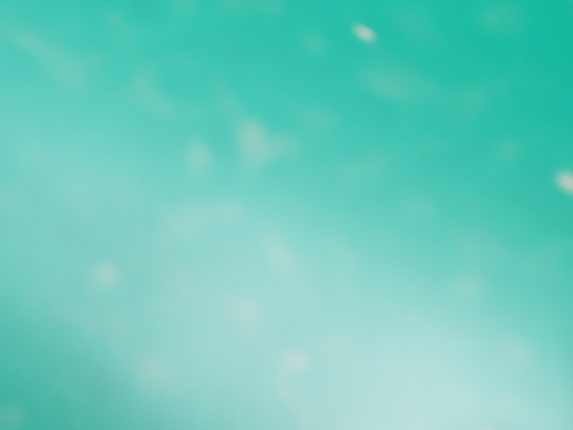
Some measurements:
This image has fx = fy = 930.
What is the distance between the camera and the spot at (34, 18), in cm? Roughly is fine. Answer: 18 cm
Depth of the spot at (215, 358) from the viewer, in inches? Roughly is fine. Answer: 6 in
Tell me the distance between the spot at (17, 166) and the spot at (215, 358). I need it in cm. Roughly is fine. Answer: 5 cm
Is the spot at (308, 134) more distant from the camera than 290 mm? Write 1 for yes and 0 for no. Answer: 0
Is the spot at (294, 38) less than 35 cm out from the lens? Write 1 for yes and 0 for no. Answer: 1
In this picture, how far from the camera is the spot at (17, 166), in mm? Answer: 172 mm
